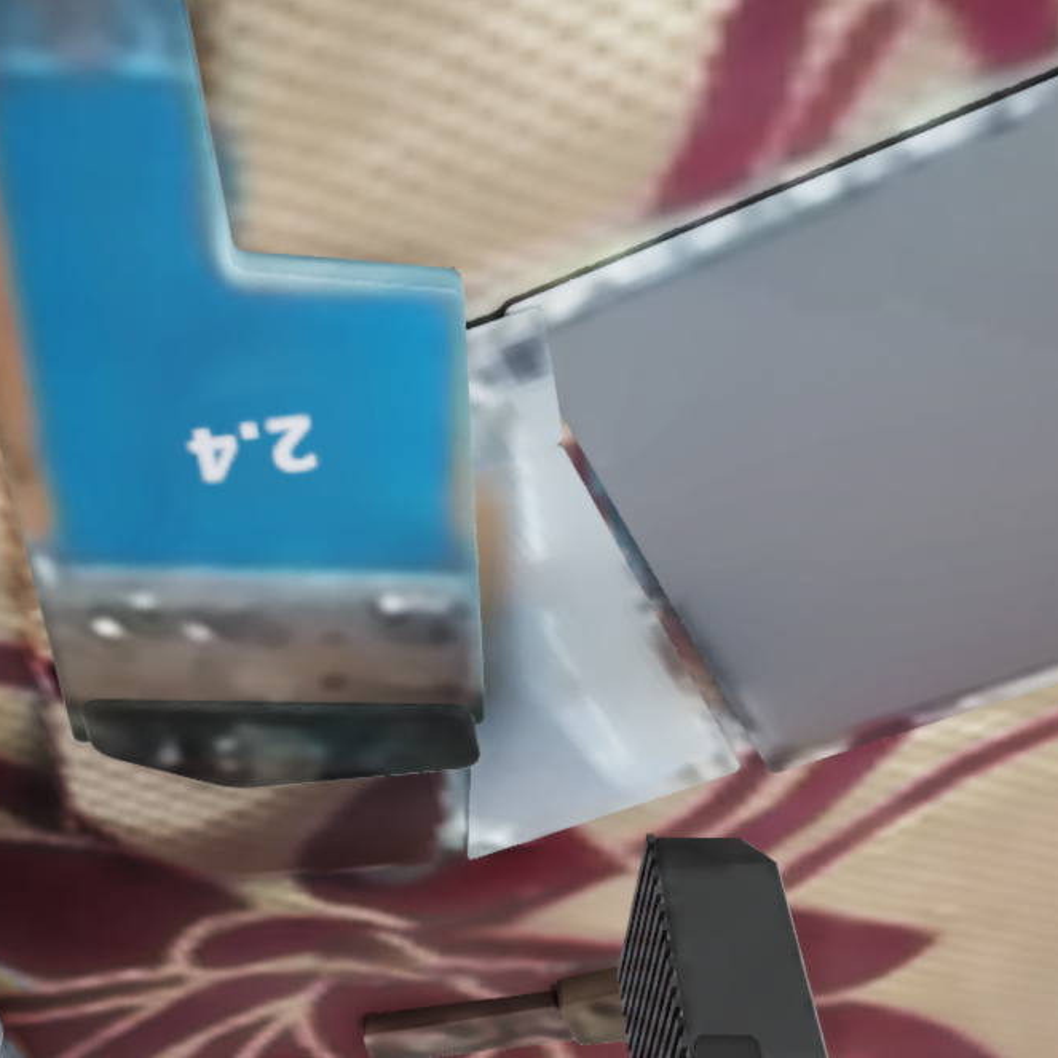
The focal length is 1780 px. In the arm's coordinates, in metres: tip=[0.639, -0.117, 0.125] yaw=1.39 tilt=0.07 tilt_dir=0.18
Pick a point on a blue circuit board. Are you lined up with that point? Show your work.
Blue circuit board: pixel (203, 385)
Where the gripper would land: (256, 501)
Gap right in the image ≈ -0.004 m
Gap up in the image ≈ 0.014 m
Image right, in the arm's axes = (cos(yaw), sin(yaw)) = (cos(1.39), sin(1.39)) = (0.180, 0.984)
Image up, in the arm's axes = (-sin(yaw), cos(yaw)) = (-0.984, 0.180)
Move = gap right * image right + gap up * image up = -0.004 * (0.180, 0.984) + 0.014 * (-0.984, 0.180) = (-0.014, -0.001) m
New position = tip + move = (0.639, -0.117) + (-0.014, -0.001) = (0.625, -0.118) m
Length of the move = sqrt((-0.014)^2 + (-0.001)^2) = 0.014 m
Lined up (within 0.02 m)? 0.014 < 0.02, so yes
